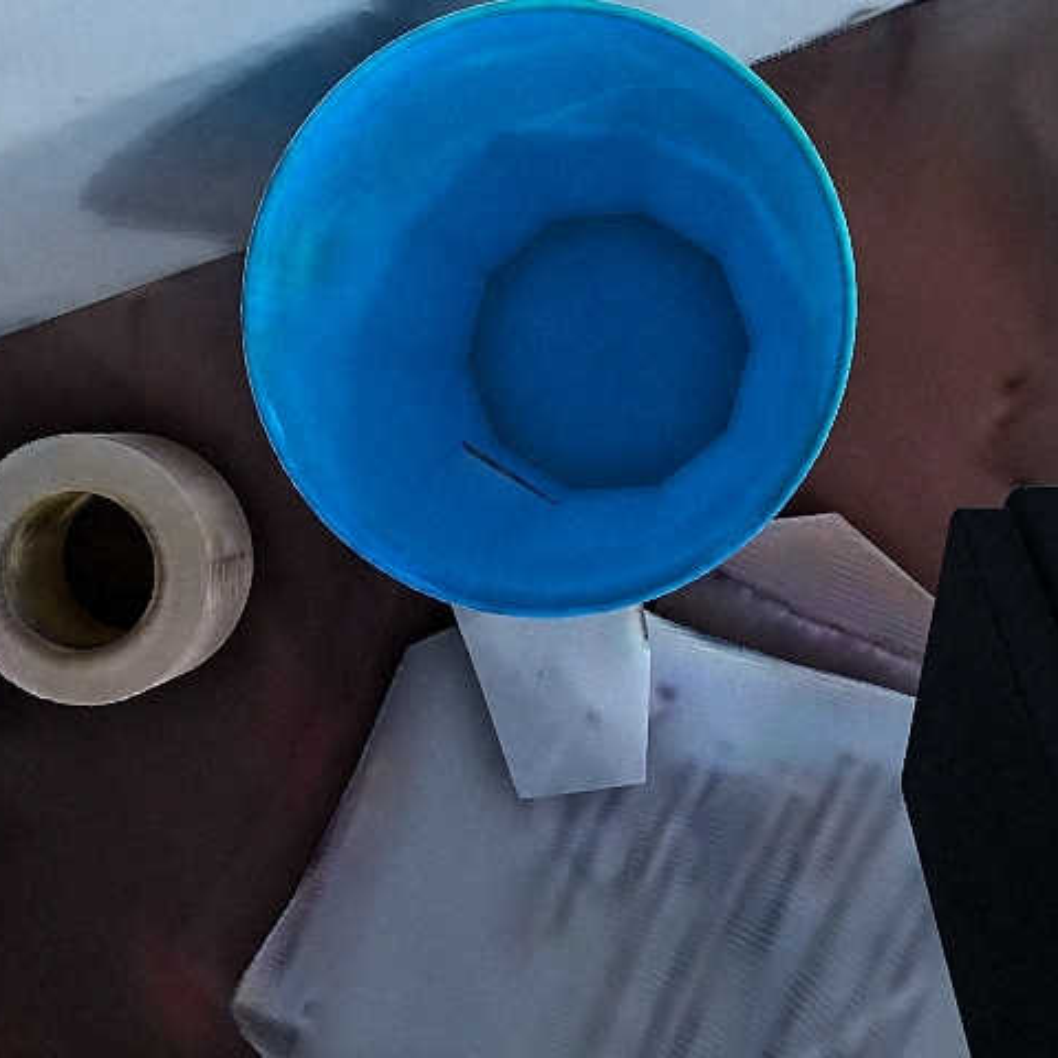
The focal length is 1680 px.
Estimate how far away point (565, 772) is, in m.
0.288
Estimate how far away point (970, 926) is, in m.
0.091
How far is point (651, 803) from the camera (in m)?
0.293
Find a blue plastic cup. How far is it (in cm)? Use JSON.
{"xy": [640, 272], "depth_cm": 28.9}
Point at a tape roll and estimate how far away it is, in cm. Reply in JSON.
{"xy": [18, 494], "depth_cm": 28.4}
